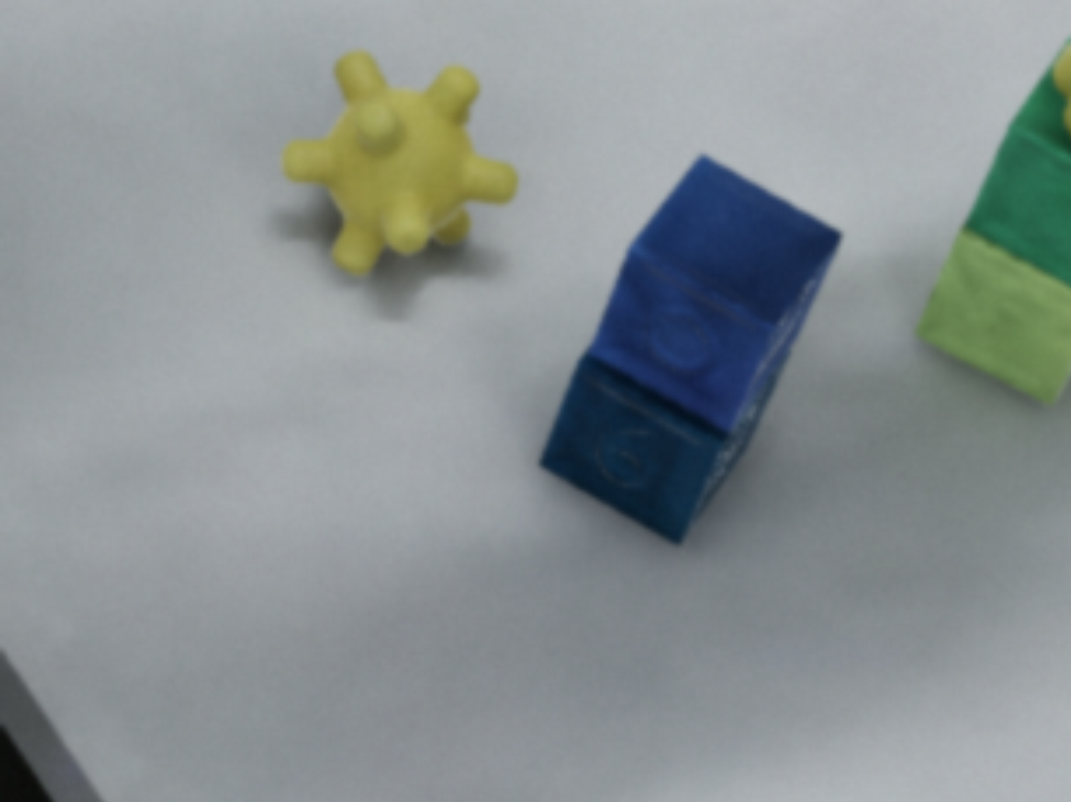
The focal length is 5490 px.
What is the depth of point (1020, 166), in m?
1.83
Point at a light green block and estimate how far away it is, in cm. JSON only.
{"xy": [1055, 327], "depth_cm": 187.0}
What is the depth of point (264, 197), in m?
1.84
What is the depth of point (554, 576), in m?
1.78
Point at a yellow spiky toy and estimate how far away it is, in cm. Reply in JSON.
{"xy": [414, 166], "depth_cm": 180.0}
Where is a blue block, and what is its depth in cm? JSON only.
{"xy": [701, 306], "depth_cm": 173.4}
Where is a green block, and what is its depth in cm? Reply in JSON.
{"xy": [1069, 236], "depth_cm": 184.1}
